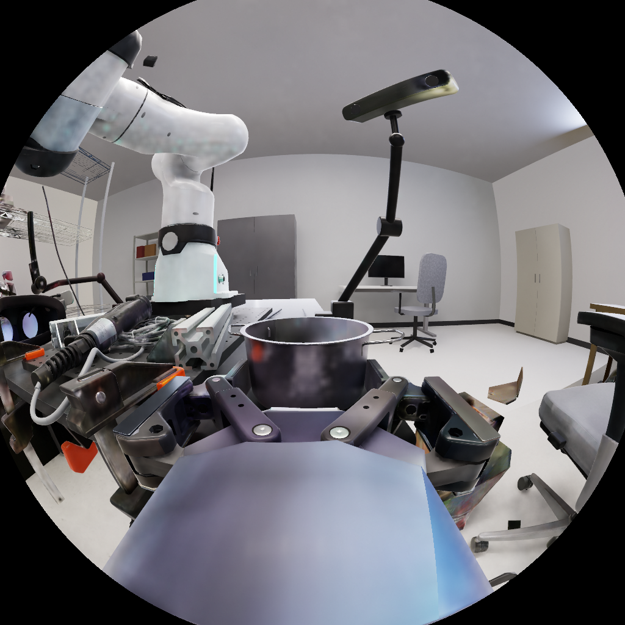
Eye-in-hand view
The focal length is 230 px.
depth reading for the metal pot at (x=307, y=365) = 0.123 m
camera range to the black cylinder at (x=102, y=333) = 0.188 m
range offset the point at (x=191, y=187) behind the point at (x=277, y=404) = 0.211 m
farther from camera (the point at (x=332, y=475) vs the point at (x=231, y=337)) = the point at (x=231, y=337)
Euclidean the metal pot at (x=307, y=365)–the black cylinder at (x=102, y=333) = 0.252 m
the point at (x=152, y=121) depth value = 0.210 m
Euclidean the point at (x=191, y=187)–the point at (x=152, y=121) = 0.154 m
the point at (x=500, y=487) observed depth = 0.508 m
